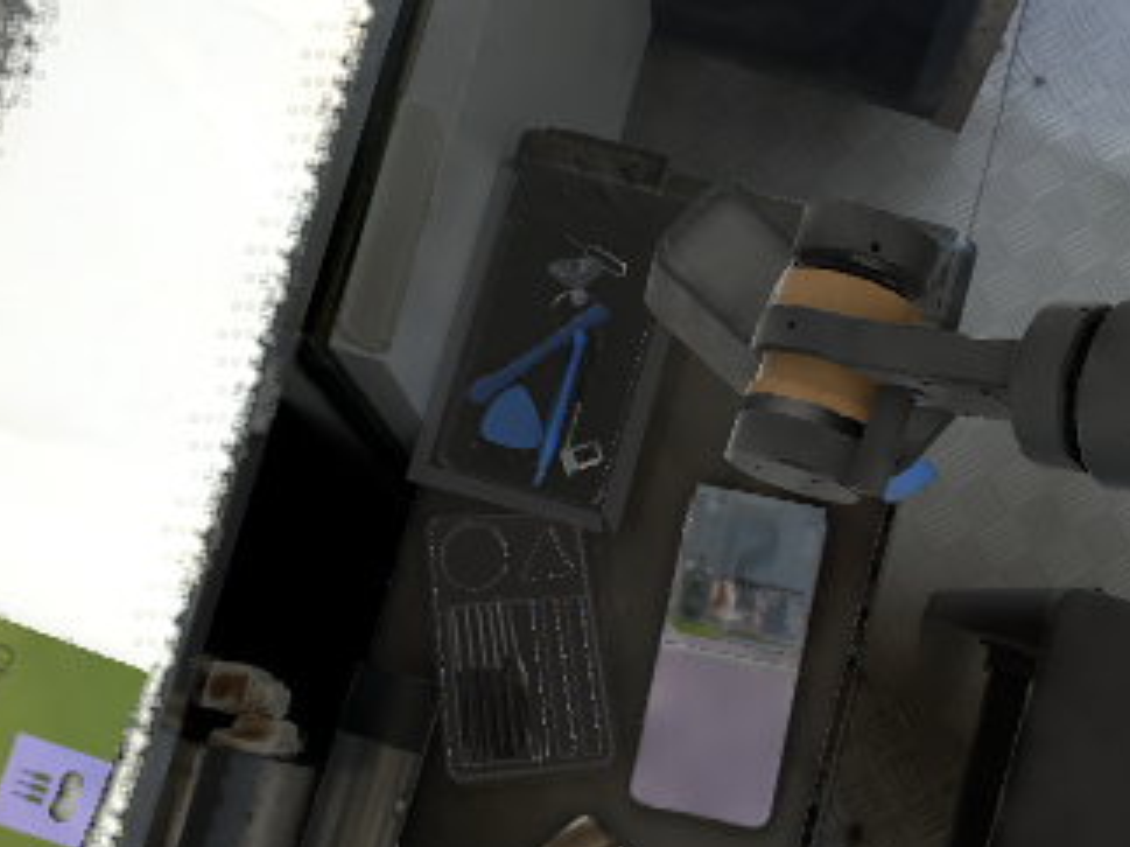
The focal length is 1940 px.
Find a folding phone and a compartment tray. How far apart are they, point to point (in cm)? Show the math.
Folding phone: at (732, 771), depth ≈ 99.3 cm
Compartment tray: at (467, 568), depth ≈ 101.5 cm
Difference in the image plane ≈ 17.2 cm
Depth difference = 101.5 - 99.3 = 2.2 cm
Distance = sqrt(difference in the image plane^2 + depth difference^2) = sqrt(17.2^2 + 2.2^2) = 17.3 cm
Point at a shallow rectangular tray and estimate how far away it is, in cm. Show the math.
Position in the image: (638, 351)
Opposite edges: (454, 316), (660, 372)
Span in pixels = sqrt((660 - 454)^2 + (372 - 316)^2) = 213 px
True span ≈ 11.3 cm
Distance = focal length * true span / span in pixels = 1940 * 11.3 / 213 = 102.9 cm
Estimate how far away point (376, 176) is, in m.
0.907
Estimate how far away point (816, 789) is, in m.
1.031
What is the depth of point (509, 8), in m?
0.964
